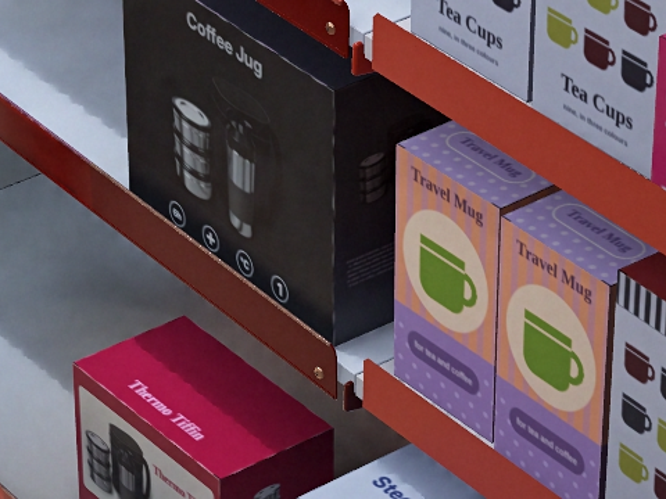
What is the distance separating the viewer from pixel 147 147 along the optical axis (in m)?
3.062

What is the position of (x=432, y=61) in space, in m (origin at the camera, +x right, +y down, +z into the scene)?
(0.076, -0.143, 2.653)

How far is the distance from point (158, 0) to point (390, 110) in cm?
25.0

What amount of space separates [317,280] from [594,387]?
0.337 meters

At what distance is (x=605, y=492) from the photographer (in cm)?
269.1

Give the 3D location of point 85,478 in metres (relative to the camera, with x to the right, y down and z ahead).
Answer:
(-0.232, 0.215, 3.264)

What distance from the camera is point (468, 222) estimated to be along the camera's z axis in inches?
107.34

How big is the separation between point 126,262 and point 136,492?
49.3 cm

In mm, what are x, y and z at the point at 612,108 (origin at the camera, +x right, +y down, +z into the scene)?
(204, -103, 2543)

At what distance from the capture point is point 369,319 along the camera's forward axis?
9.626ft

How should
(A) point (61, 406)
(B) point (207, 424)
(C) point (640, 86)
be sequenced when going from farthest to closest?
(A) point (61, 406) > (B) point (207, 424) > (C) point (640, 86)

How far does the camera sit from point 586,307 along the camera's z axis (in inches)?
103.51

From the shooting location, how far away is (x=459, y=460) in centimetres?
280.1

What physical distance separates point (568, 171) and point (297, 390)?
928mm

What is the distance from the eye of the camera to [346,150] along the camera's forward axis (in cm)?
282.5

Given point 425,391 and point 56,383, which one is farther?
point 56,383

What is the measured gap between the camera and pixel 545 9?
2565mm

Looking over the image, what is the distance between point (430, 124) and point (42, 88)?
0.545m

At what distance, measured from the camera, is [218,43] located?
2905mm

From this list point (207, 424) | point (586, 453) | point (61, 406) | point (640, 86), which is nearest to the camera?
point (640, 86)

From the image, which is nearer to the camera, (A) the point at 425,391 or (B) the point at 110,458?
(A) the point at 425,391

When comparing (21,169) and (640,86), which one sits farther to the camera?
(21,169)

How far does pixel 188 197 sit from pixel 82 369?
0.806 feet
